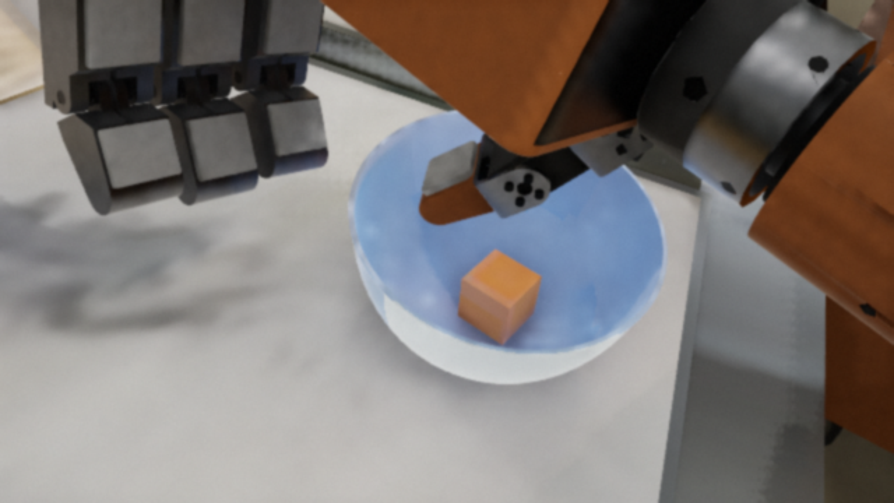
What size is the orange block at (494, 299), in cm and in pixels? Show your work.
True size ≈ 4.0 cm
Endpoints: (476, 328), (519, 262)
Size in the image = √((519 - 476)² + (328 - 262)²) = 79 px
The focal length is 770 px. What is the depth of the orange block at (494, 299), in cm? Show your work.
Distance from the camera = focal length × true size / size in the image = 770 × 4.0 / 79 = 39.0 cm
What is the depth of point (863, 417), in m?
0.626
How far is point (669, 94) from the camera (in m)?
0.159
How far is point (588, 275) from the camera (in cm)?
40.6
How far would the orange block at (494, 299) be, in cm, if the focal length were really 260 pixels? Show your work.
Distance from the camera = focal length × true size / size in the image = 260 × 4.0 / 79 = 13.2 cm
